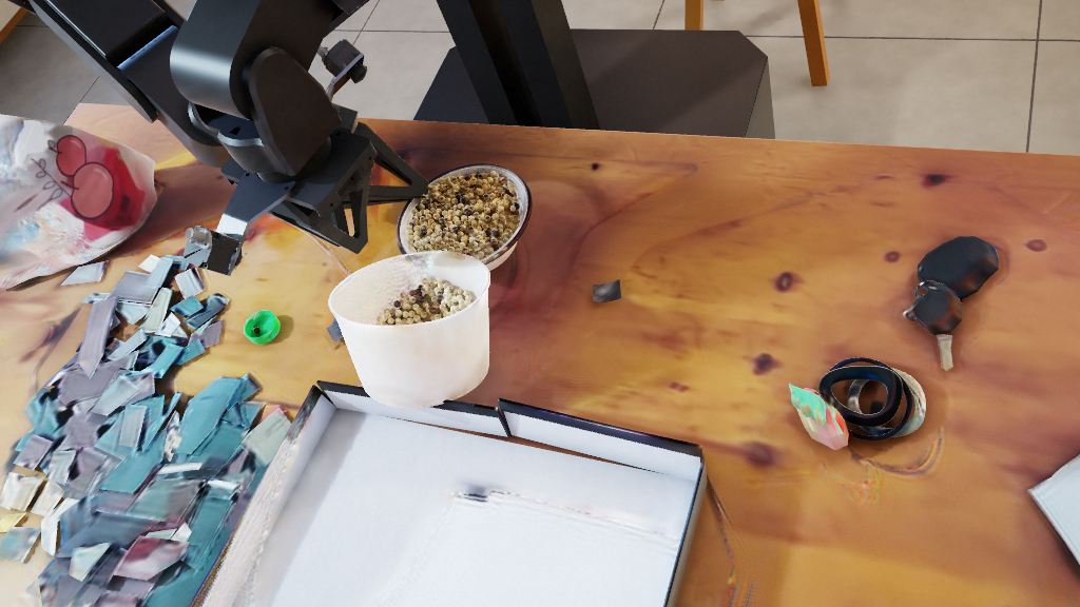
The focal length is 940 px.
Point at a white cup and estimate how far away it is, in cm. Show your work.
Position in the image: (384, 373)
Edge pixels: (340, 329), (489, 329)
Size in the image = 489 − 340 = 149 px
Actual size ≈ 10.7 cm
Distance = focal length × actual size / size in the image = 940 × 10.7 / 149 = 67.5 cm
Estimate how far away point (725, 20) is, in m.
2.003
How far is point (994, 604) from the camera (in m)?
0.554
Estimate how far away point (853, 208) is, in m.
0.737
